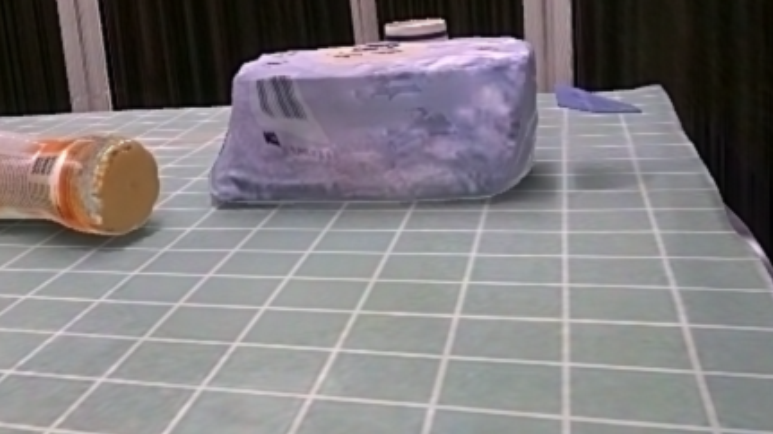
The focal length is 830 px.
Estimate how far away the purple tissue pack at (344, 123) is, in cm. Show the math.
Real span ≈ 20.8 cm
Edge pixels: (228, 128), (537, 115)
Apparent span = √((537 - 228)² + (128 - 115)²) = 309 px
Depth = focal length × real span / apparent span = 830 × 20.8 / 309 = 55.9 cm
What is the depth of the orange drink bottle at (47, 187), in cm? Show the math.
Real span ≈ 5.3 cm
Edge pixels: (45, 218), (51, 140)
Apparent span = √((51 - 45)² + (218 - 140)²) = 78 px
Depth = focal length × real span / apparent span = 830 × 5.3 / 78 = 56.4 cm
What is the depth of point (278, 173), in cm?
57.2
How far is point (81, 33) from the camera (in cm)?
123.8
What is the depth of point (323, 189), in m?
0.563
